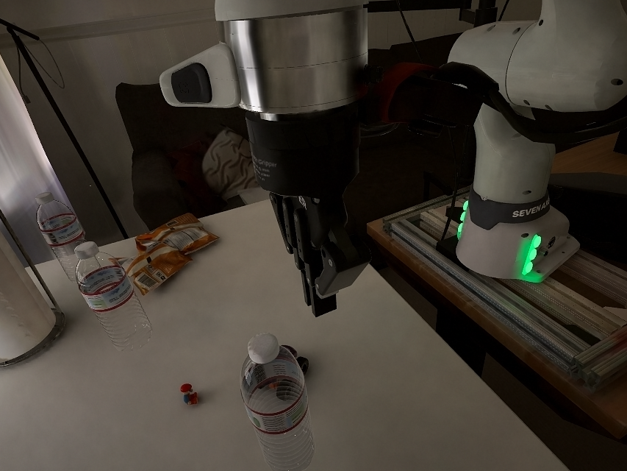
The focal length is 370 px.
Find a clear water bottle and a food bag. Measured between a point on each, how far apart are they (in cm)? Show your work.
Clear water bottle: at (279, 383), depth ≈ 33.8 cm
Food bag: at (148, 277), depth ≈ 71.0 cm
Offset across the image ≈ 28.5 cm
Depth offset = 71.0 - 33.8 = 37.2 cm
Distance = √(offset across the image² + depth offset²) = √(28.5² + 37.2²) = 46.9 cm
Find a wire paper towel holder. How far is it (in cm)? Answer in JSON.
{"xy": [16, 240], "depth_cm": 60.7}
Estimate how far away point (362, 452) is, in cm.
43.8
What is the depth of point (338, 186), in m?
0.24
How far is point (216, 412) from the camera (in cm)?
50.0
